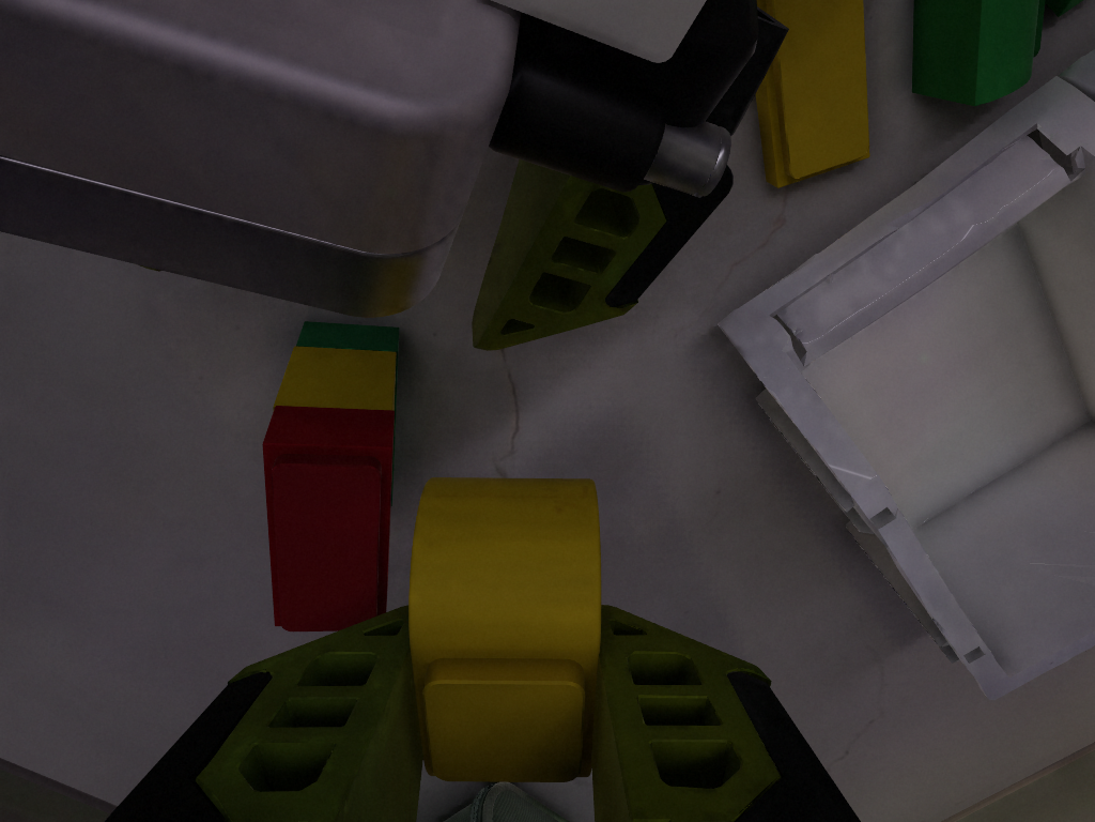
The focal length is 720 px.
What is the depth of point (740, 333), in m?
0.233
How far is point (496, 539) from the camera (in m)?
0.120
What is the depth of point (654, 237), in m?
0.128
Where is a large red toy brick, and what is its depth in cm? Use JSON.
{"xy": [332, 491], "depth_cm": 18.4}
